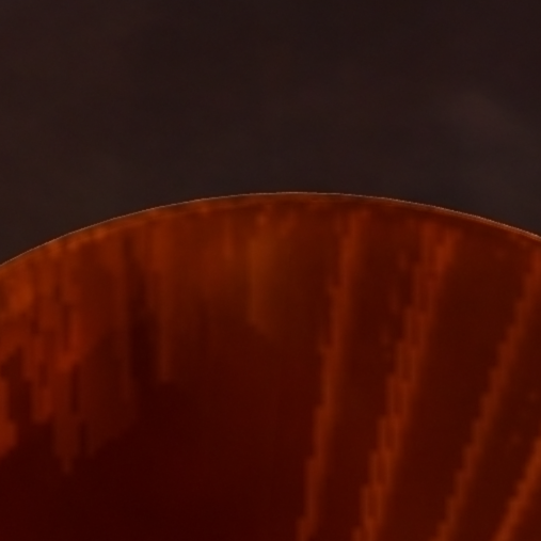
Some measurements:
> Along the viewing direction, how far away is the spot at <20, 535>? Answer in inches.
About 4.6 inches
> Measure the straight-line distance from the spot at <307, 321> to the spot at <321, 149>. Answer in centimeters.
About 12.4 centimeters
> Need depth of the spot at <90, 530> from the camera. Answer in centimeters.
About 12.6 centimeters
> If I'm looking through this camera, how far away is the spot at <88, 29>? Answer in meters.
About 0.257 meters
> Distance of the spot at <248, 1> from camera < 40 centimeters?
Yes
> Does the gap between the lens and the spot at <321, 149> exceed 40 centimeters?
No
